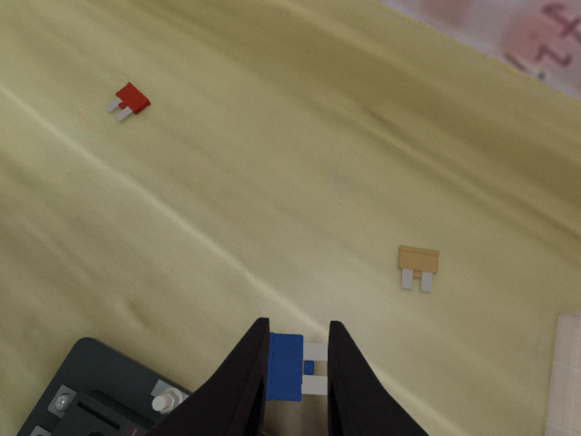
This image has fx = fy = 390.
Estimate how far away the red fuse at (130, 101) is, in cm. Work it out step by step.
Real size ≈ 2.0 cm
Edges: (115, 117), (140, 91)
Apparent size = √((140 − 115)² + (117 − 91)²) = 36 px
Depth = focal length × real size ÷ apparent size = 390 × 2.0 ÷ 36 = 21.7 cm
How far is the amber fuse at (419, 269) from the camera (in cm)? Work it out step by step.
Real size ≈ 1.8 cm
Edges: (397, 266), (437, 272)
Apparent size = √((437 − 397)² + (272 − 266)²) = 40 px
Depth = focal length × real size ÷ apparent size = 390 × 1.8 ÷ 40 = 17.6 cm
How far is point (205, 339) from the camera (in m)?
0.173
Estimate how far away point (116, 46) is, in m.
0.234
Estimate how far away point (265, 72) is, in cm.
22.5
